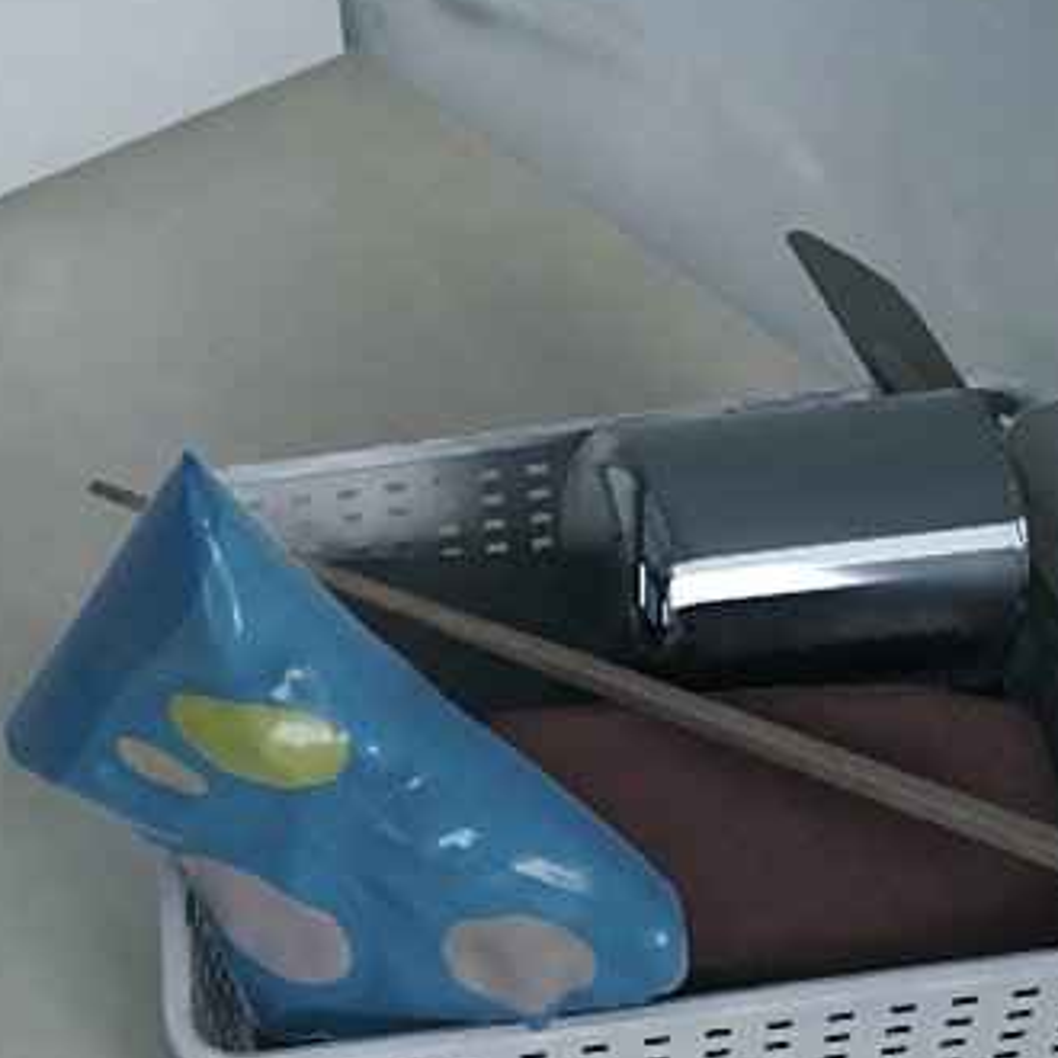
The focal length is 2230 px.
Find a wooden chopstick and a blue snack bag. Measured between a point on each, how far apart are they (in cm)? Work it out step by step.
Wooden chopstick: at (809, 758), depth ≈ 42.0 cm
Blue snack bag: at (402, 854), depth ≈ 38.9 cm
Offset across the image ≈ 7.9 cm
Depth offset = 42.0 − 38.9 = 3.1 cm
Total distance = √(offset across the image² + depth offset²) = √(7.9² + 3.1²) = 8.5 cm
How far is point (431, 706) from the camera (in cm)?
40.1
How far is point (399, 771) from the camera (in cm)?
38.4
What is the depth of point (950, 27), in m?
0.56
